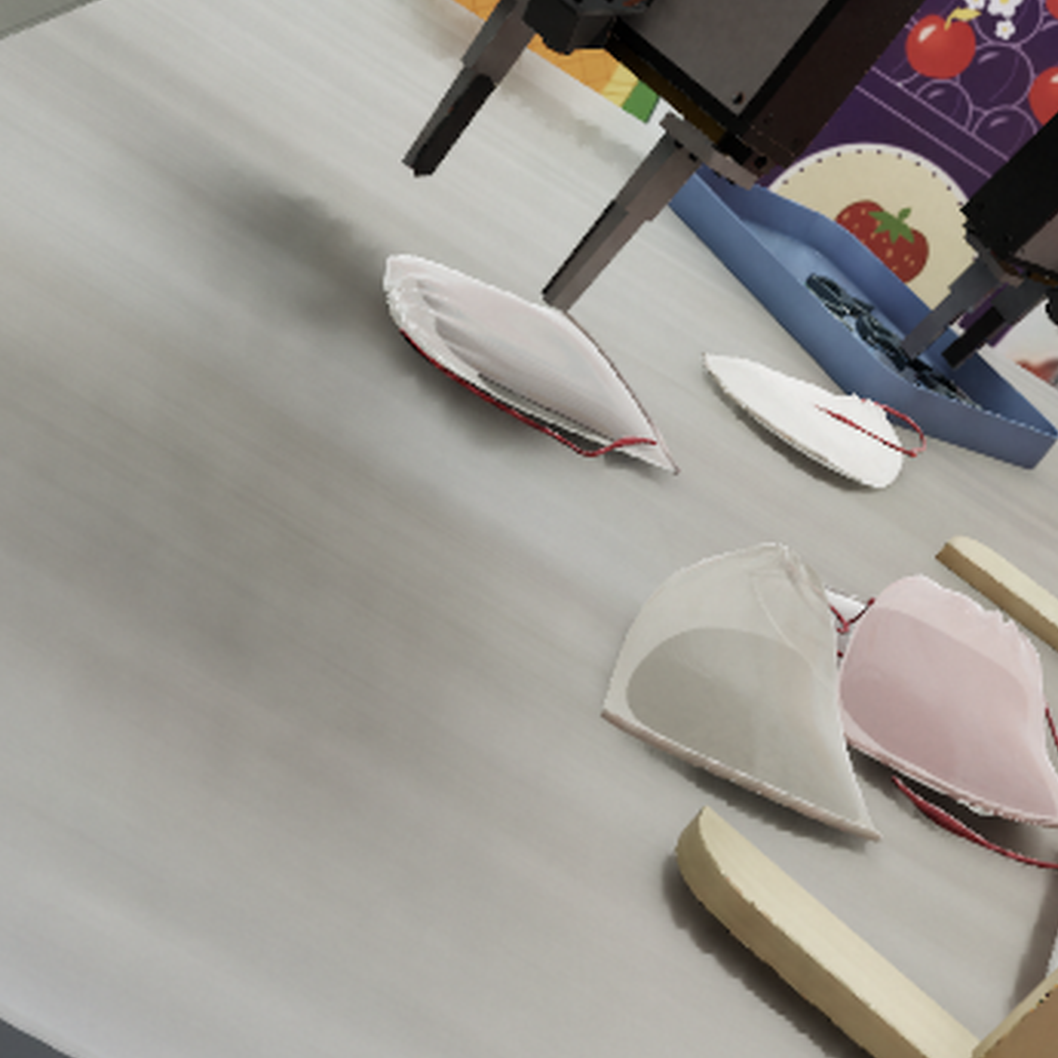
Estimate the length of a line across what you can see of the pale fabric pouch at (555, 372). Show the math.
Actual size ~ 13.8 cm
Edge pixels: (383, 277), (659, 430)
Size in pixels = sqrt((659 - 383)**2 + (430 - 277)**2) = 316 px
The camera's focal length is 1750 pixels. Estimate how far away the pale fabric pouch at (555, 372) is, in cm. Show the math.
Distance from the camera = focal length * actual size / size in pixels = 1750 * 13.8 / 316 = 76.4 cm
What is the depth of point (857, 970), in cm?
46.5
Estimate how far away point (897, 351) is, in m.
1.120
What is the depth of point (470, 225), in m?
0.875
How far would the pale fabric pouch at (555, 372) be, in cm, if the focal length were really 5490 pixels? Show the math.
Distance from the camera = focal length * actual size / size in pixels = 5490 * 13.8 / 316 = 239.8 cm
